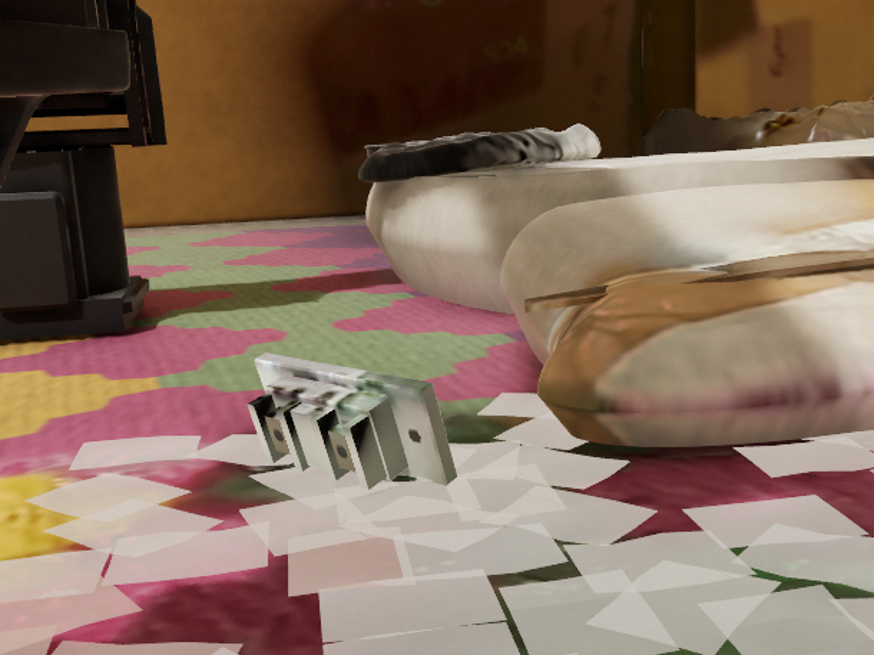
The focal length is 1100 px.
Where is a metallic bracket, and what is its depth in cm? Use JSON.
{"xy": [307, 399], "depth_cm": 23.8}
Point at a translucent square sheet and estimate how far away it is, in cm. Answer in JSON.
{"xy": [817, 648], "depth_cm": 15.6}
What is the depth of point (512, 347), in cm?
36.7
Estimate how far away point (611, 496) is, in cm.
22.4
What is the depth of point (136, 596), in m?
0.185
